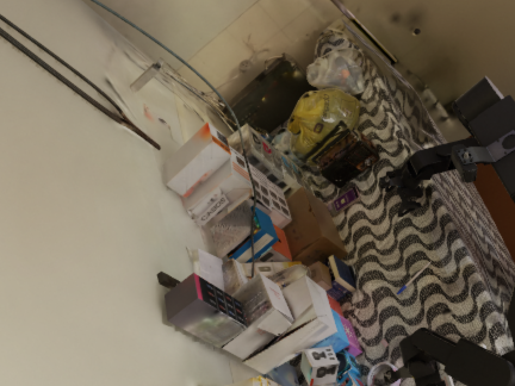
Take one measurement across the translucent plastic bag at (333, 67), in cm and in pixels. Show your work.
Actual size ≈ 20.5 cm
Opposite edges: (310, 64), (362, 71)
Apparent size = √((362 - 310)² + (71 - 64)²) = 52 px
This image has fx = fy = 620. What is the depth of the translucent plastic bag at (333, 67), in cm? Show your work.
Depth = focal length · actual size / apparent size = 620 · 20.5 / 52 = 244.4 cm
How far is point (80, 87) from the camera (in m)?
2.011
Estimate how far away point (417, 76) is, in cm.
291.6
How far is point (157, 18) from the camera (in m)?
2.482
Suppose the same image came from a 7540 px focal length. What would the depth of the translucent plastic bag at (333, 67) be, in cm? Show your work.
Depth = focal length · actual size / apparent size = 7540 · 20.5 / 52 = 2972.5 cm
